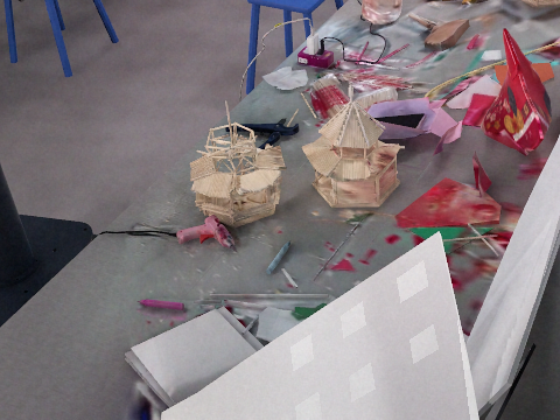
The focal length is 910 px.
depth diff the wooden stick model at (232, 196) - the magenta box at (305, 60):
-2 ft.
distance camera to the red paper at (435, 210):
7 ft.
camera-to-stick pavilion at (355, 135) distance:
7 ft.
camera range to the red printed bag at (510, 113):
7 ft.
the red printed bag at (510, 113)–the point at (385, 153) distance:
1 ft.
